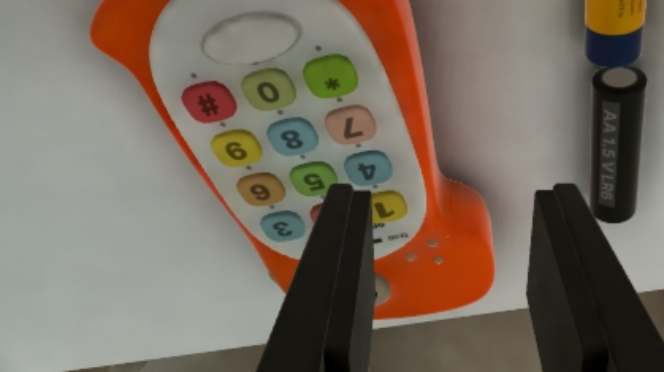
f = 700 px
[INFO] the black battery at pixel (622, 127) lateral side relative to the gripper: right
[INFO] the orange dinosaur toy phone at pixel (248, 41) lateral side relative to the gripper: left
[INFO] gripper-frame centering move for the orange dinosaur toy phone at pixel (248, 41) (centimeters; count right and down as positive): (-4.3, -2.3)
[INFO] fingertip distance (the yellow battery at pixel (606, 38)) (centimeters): 7.4
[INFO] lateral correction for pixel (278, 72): left
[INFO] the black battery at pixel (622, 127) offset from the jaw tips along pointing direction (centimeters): 6.5
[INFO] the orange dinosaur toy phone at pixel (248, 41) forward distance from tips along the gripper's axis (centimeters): 4.6
